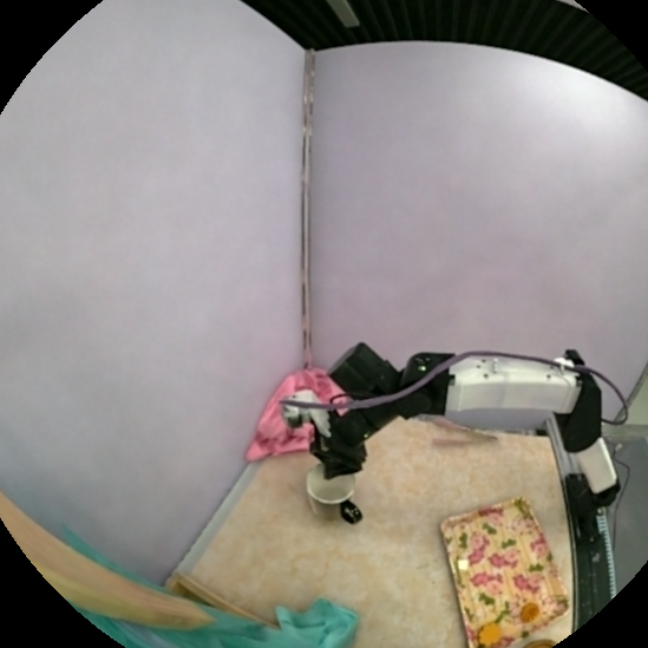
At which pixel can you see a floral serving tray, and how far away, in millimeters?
[491, 567], 281 millimeters

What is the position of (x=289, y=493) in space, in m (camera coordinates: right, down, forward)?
(-0.074, 0.349, 0.481)

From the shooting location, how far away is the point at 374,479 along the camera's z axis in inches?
19.92

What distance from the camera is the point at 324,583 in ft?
1.019

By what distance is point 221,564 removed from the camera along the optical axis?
12.95 inches

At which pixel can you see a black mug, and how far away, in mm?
(335, 490), 477 mm

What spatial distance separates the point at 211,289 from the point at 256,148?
0.265 m

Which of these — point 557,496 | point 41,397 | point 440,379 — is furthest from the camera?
point 557,496

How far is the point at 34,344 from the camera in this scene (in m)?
0.151

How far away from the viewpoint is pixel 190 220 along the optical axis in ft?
1.056

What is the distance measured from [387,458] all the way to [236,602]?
17.40 inches

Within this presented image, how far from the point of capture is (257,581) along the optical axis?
30.9cm

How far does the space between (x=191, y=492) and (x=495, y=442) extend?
2.256ft

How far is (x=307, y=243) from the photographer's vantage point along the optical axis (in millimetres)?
632

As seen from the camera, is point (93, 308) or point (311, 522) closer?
point (93, 308)

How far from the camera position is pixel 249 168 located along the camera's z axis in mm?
405

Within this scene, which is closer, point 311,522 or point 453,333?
point 311,522

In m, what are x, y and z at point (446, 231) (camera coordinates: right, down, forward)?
(0.260, -0.196, 0.514)

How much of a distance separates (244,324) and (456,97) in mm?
639
